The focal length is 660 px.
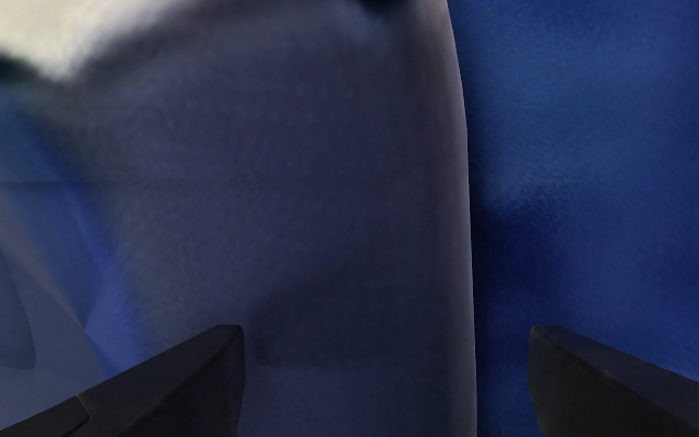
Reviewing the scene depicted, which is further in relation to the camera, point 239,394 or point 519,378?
point 519,378

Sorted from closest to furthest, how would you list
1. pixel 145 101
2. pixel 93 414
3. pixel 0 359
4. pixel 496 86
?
pixel 93 414 < pixel 145 101 < pixel 496 86 < pixel 0 359

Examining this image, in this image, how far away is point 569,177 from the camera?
0.122 metres

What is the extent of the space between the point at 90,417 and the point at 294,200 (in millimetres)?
43

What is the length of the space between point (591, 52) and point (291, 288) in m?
0.067

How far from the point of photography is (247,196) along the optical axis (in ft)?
0.330

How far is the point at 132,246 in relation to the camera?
0.111 m

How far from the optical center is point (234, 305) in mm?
108

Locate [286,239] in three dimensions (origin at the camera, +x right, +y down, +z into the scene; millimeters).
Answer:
(-10, 3, 101)

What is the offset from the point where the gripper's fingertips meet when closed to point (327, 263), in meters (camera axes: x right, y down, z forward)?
(-0.009, -0.016, -0.006)

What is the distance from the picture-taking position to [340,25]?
8.5cm

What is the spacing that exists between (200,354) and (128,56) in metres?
0.042

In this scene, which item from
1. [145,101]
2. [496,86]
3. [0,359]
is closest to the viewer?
[145,101]

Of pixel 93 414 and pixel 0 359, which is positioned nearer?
pixel 93 414

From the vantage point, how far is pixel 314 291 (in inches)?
4.04

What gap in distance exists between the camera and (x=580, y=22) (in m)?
0.115

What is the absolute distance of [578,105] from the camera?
0.389ft

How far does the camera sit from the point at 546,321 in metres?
0.128

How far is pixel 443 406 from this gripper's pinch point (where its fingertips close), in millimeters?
15

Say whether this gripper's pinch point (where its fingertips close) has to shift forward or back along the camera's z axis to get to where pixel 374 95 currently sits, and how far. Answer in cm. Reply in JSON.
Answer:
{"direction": "back", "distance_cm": 1.7}

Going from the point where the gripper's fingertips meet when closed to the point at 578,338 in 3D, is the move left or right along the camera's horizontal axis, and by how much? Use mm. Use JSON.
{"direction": "right", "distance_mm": 27}

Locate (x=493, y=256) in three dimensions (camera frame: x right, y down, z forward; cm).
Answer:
(2.8, 0.7, 12.8)

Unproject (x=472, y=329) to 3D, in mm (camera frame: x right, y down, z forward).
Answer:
(23, 20, 121)

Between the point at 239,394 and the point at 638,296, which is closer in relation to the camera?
the point at 239,394

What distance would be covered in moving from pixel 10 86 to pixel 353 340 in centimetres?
6.4

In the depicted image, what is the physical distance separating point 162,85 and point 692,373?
107 millimetres
